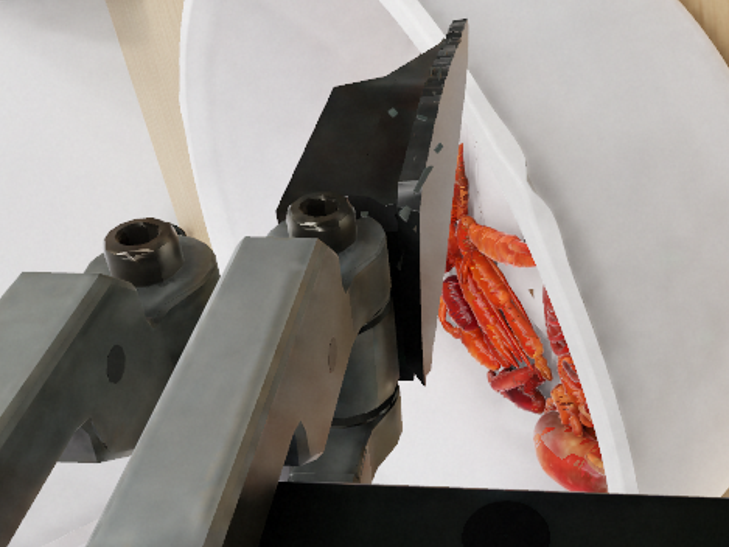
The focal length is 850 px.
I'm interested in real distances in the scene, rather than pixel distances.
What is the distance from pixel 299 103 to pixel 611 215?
18.7 cm

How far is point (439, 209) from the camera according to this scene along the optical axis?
0.09 m

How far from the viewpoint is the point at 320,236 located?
0.07 m

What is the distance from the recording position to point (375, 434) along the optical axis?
0.254 feet

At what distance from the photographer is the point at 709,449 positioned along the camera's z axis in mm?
192

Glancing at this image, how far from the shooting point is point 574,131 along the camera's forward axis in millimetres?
176

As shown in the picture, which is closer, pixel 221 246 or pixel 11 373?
pixel 11 373

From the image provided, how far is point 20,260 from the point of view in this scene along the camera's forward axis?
0.75m

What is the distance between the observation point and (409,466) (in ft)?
1.14

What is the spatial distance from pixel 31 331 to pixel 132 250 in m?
0.01

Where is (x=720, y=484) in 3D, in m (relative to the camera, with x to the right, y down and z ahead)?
(0.093, 0.056, 0.212)

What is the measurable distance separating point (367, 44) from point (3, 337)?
0.28 m

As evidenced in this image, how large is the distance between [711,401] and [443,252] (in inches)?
4.74

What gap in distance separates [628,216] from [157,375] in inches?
5.14

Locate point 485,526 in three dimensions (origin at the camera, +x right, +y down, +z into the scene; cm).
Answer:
(0.7, 1.4, 4.5)

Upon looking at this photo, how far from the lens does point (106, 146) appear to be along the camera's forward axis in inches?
30.10

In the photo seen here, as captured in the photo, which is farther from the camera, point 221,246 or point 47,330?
point 221,246

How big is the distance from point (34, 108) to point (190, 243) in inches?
28.24

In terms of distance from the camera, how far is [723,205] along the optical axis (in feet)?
0.61

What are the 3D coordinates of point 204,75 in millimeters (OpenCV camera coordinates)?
(-53, -69, 310)
